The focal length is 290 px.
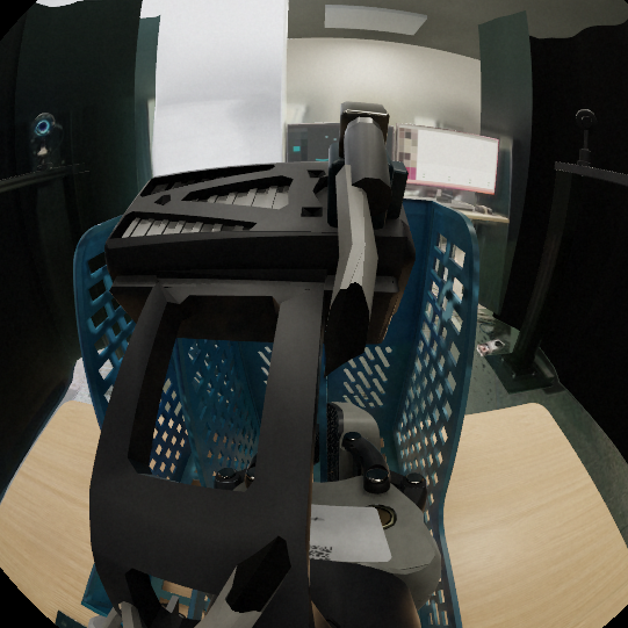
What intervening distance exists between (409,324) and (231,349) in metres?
0.158

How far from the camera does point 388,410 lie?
31.2 cm

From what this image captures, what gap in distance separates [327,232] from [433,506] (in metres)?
0.218

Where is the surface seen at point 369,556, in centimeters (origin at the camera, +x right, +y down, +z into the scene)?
(1.4, 6.7, 5.9)

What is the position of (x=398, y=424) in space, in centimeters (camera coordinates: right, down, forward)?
(9.4, 12.5, 30.3)

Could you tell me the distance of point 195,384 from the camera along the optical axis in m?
0.305

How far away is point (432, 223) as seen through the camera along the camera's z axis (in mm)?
197

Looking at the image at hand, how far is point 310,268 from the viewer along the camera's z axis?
0.167 ft

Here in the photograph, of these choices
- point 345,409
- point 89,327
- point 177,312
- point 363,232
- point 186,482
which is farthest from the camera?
point 186,482

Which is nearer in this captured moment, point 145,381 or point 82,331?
point 145,381

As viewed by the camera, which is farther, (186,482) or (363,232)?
(186,482)

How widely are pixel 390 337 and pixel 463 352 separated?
0.356ft

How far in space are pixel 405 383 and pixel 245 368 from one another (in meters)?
0.163

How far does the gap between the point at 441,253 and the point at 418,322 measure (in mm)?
76

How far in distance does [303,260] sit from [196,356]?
0.152 metres

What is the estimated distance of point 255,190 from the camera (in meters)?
0.060

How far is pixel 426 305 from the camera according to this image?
22.1 centimetres

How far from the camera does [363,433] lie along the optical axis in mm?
132

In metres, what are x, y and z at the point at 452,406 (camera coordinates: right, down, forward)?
(0.086, 0.059, 0.163)

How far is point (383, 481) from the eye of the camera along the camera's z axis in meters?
0.088

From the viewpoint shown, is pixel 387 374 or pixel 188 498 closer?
pixel 188 498

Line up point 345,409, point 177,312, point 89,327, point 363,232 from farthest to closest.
point 89,327 → point 345,409 → point 177,312 → point 363,232

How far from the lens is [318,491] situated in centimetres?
9.2
